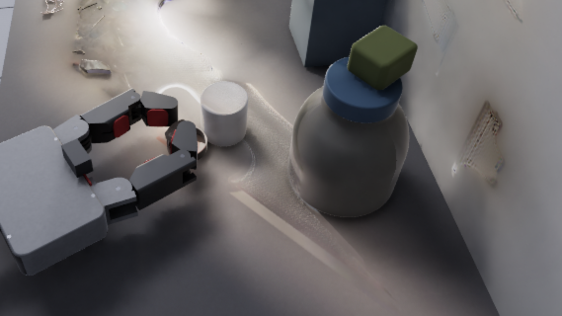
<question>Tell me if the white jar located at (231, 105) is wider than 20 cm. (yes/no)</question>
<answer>No.</answer>
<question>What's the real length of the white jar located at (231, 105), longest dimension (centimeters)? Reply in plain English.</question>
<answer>9.6 cm.</answer>
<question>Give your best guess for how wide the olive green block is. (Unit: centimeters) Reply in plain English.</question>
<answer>Around 7.0 cm across.</answer>
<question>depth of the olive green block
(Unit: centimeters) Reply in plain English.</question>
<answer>Around 65.5 cm.</answer>
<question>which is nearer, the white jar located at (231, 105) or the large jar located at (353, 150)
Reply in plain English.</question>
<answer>Should be the large jar.</answer>
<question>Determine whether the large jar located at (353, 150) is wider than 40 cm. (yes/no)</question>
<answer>No.</answer>
